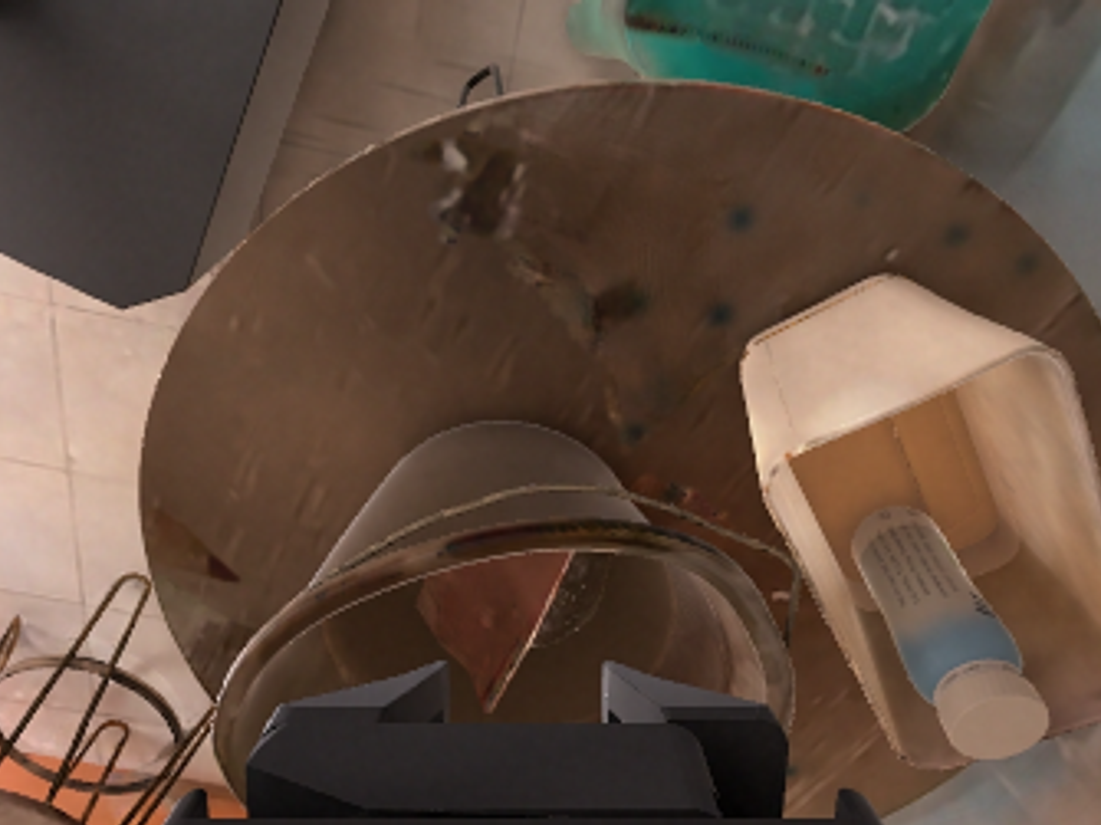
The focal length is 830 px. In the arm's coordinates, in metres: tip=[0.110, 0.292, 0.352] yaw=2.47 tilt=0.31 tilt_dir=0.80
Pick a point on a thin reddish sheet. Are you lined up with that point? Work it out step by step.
Thin reddish sheet: at (520, 645)
Going straight down, the gripper lands at: (543, 317)
Offset right in the image ≈ -0.008 m
Offset up in the image ≈ -0.148 m
Image right, in the arm's axes = (cos(yaw), sin(yaw)) = (cos(2.47), sin(2.47)) = (-0.783, 0.622)
Image up, in the arm's axes = (-sin(yaw), cos(yaw)) = (-0.622, -0.783)
Move = offset right * image right + offset up * image up = -0.008 * (-0.783, 0.622) + (-0.148) * (-0.622, -0.783) = (0.098, 0.111) m
New position = tip + move = (0.110, 0.292) + (0.098, 0.111) = (0.208, 0.403) m
Length of the move = sqrt(0.098^2 + 0.111^2) = 0.148 m
Lined up (within 0.02 m)? 0.148 >= 0.02, so no
